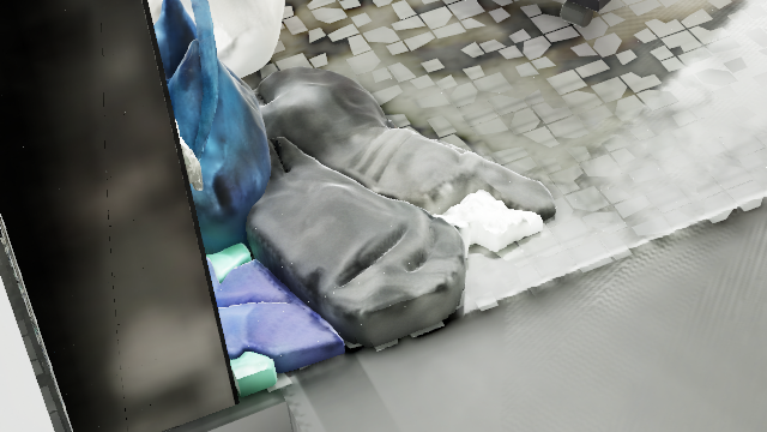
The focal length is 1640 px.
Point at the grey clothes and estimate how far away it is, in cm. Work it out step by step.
Position in the image: (334, 252)
Edges: (251, 206), (455, 310)
Span in pixels = √((455 − 251)² + (310 − 206)²) = 229 px
Physical span ≈ 32.5 cm
Depth = focal length × physical span ÷ span in pixels = 1640 × 32.5 ÷ 229 = 232.8 cm
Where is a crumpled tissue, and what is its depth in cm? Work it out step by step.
Position in the image: (472, 215)
Edges: (475, 192), (501, 248)
Span in pixels = √((501 − 475)² + (248 − 192)²) = 62 px
Physical span ≈ 8.6 cm
Depth = focal length × physical span ÷ span in pixels = 1640 × 8.6 ÷ 62 = 227.5 cm
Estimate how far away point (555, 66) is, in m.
2.57
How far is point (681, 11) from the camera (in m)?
2.65
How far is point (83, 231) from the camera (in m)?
1.84
